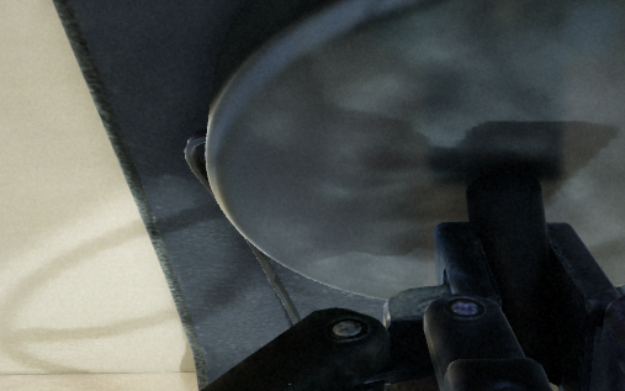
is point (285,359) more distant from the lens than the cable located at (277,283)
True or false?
False.

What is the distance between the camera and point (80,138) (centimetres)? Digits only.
19.9

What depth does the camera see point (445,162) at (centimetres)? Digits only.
15.8

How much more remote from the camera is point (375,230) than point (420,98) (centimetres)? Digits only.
4.0

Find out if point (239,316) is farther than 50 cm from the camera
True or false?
False.

